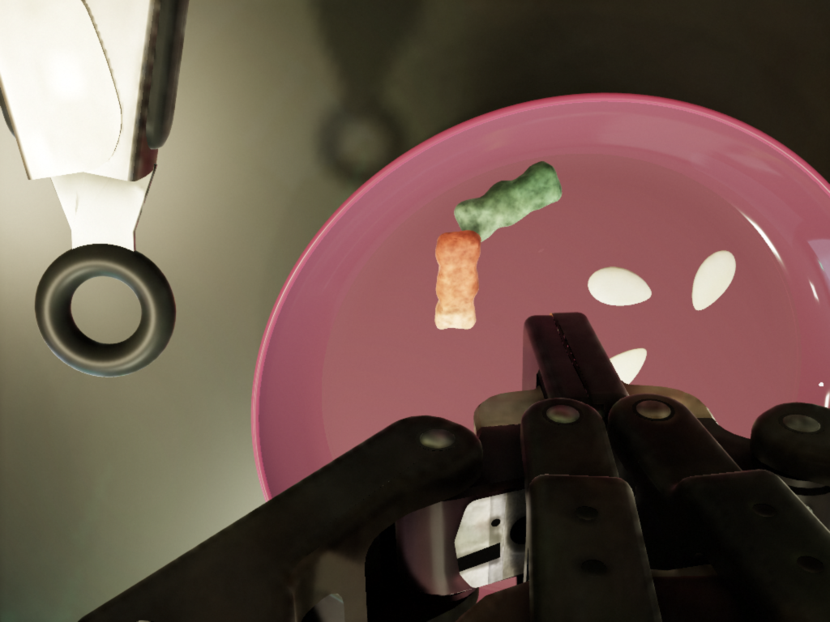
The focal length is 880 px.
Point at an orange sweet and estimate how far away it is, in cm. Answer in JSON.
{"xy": [455, 273], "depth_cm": 24.4}
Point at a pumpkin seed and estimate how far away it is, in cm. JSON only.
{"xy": [622, 291], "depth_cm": 25.7}
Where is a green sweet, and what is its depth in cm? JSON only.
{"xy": [519, 196], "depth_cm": 24.2}
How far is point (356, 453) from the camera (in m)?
0.114
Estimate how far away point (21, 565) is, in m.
0.285
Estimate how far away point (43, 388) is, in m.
0.265
